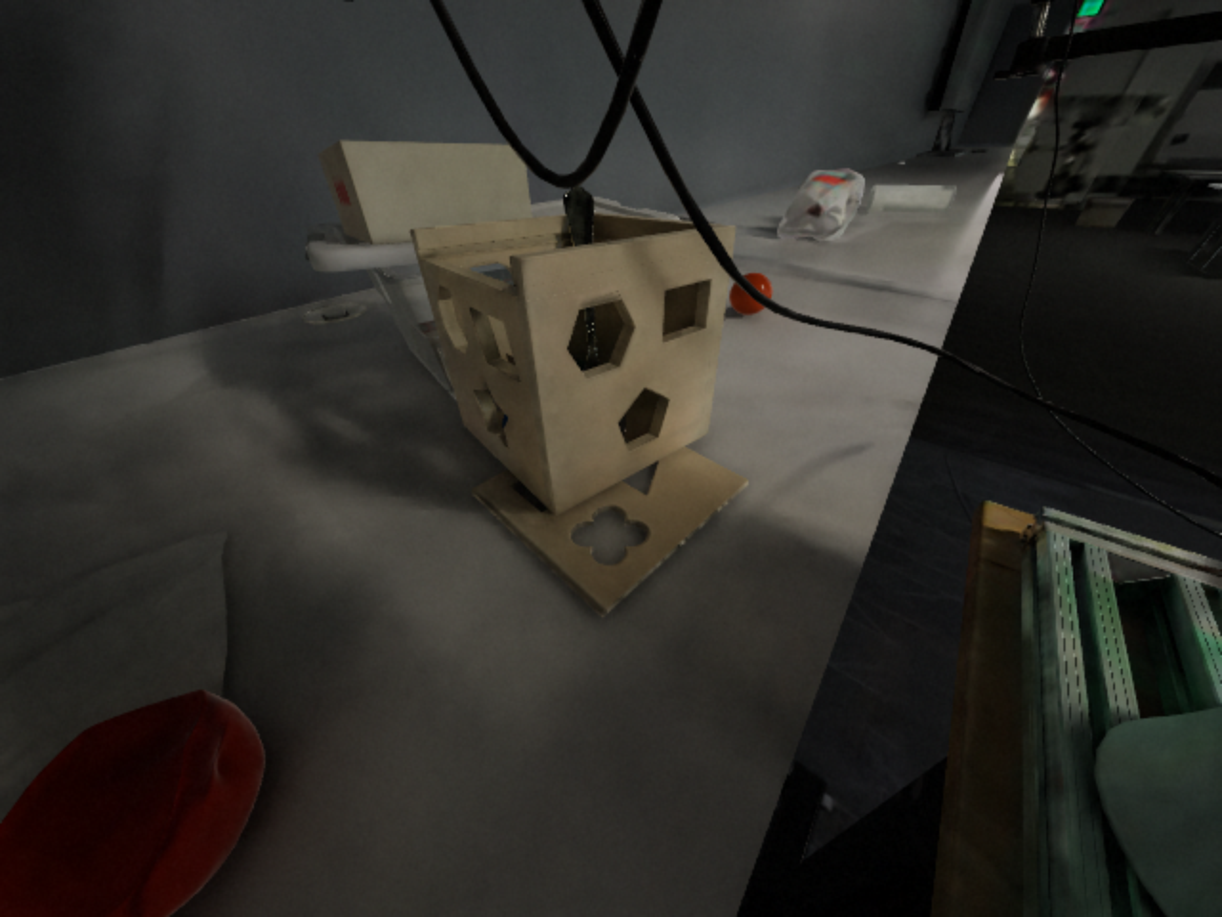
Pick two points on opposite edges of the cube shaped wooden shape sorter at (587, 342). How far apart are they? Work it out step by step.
Actual span ≈ 19.5 cm
Endpoints: (450, 381), (725, 304)
Span in the image = √((725 − 450)² + (381 − 304)²) = 286 px
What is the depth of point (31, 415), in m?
0.361
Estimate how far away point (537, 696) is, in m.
0.171
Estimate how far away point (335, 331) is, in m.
0.513
